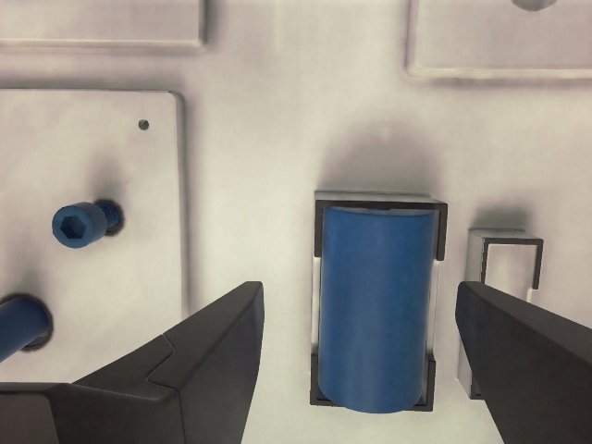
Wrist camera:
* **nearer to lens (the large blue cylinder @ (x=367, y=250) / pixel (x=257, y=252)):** the large blue cylinder @ (x=367, y=250)
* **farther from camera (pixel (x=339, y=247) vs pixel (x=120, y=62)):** pixel (x=120, y=62)
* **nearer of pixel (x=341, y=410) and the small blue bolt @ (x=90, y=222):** the small blue bolt @ (x=90, y=222)
